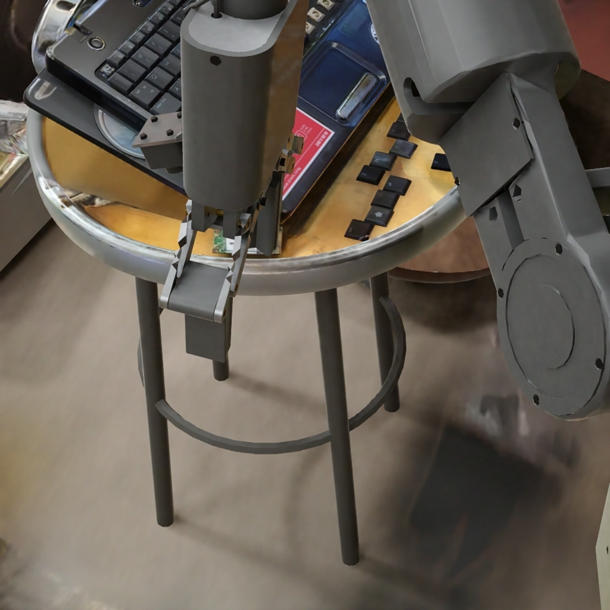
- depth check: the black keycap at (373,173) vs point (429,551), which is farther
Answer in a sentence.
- For the black keycap at (373,173) versus point (429,551), the deeper object is point (429,551).
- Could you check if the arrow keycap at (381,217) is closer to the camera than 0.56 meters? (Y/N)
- N
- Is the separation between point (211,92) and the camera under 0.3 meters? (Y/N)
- N
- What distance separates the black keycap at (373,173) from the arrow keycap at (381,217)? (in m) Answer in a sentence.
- The Euclidean distance from the black keycap at (373,173) to the arrow keycap at (381,217) measures 0.049 meters.
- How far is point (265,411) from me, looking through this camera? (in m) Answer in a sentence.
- By my estimate, point (265,411) is 1.487 meters from the camera.
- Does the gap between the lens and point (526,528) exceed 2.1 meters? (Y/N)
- N
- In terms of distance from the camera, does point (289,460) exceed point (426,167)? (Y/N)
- Y
